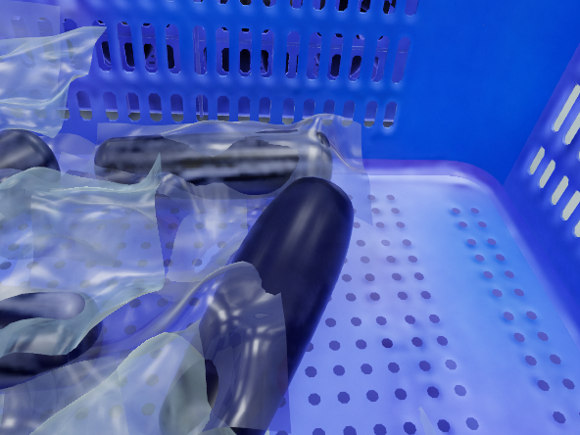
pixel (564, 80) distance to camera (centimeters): 27
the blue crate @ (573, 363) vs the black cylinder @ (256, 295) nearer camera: black cylinder
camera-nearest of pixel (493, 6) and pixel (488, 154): pixel (493, 6)
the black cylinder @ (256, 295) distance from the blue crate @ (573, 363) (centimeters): 16
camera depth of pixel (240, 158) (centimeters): 28
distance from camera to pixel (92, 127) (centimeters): 31
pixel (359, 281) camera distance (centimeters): 27
